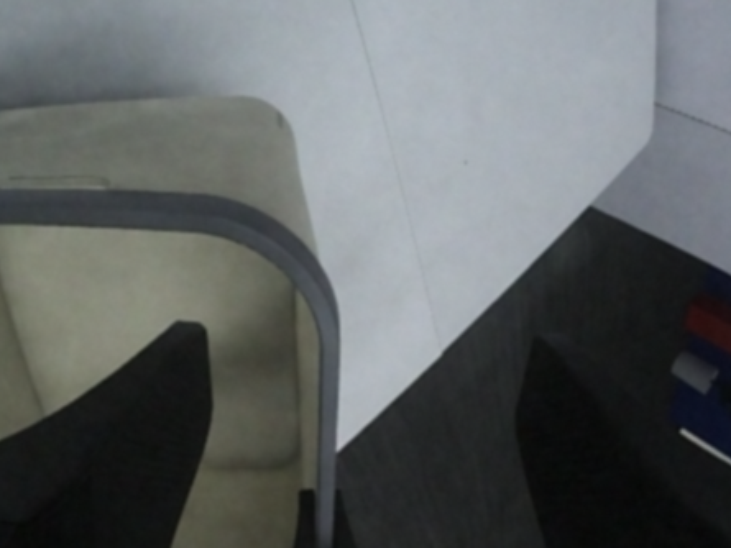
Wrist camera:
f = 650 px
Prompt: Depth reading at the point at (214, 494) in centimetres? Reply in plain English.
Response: Around 50.8 centimeters.

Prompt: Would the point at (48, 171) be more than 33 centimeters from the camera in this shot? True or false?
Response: False.

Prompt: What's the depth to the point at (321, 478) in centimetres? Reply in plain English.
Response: Its depth is about 25.3 centimeters.

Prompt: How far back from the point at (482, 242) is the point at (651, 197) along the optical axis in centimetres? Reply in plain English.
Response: About 47.7 centimeters further away.

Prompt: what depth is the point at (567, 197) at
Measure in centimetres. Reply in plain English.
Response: Roughly 96.7 centimeters from the viewpoint.

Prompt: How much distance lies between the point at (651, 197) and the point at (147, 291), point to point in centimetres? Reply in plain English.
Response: 119.6 centimeters or so.

